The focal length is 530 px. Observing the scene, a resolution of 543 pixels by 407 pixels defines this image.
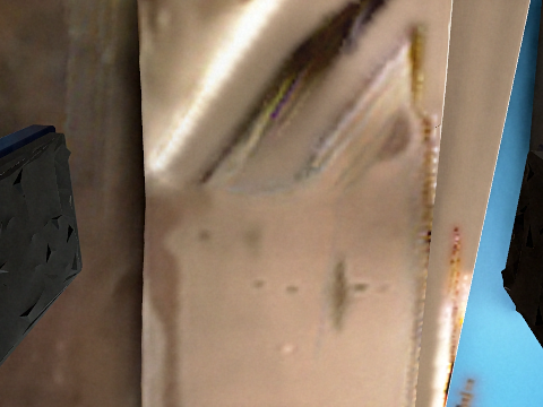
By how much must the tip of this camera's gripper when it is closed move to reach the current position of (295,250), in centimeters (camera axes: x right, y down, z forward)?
(0.1, 0.7, 0.8)

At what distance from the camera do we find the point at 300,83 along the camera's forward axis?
95 millimetres

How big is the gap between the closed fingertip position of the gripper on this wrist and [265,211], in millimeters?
8

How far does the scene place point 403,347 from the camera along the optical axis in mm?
104

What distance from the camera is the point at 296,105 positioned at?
0.095 metres

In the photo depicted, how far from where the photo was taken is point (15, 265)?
0.075 meters

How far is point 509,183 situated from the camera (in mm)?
141

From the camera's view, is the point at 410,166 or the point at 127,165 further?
the point at 127,165

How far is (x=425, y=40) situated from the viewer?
0.095m

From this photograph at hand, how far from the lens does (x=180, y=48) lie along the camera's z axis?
3.67 inches

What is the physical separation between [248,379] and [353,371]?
0.81 inches

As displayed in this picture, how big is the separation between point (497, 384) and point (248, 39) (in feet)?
0.397

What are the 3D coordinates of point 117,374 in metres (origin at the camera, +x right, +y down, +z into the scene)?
(-0.036, 0.040, 0.129)

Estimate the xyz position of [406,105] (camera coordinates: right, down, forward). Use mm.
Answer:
(25, -18, 96)

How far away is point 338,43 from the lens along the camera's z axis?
3.70 inches

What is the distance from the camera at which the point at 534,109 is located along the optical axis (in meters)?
0.136

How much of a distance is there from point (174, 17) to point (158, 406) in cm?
7.1

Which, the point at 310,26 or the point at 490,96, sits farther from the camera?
the point at 490,96

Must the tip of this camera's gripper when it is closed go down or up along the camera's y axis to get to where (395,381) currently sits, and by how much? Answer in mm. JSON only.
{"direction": "down", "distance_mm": 34}

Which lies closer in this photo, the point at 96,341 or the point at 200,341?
the point at 200,341

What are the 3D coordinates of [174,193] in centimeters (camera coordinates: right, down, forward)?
(-1.7, -0.2, 9.7)

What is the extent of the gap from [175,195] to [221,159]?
10mm

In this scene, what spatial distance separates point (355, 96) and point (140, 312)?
2.77 inches

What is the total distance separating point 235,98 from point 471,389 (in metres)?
0.112

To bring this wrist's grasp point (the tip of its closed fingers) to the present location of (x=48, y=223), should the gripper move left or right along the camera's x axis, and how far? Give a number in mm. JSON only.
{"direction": "left", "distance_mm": 38}
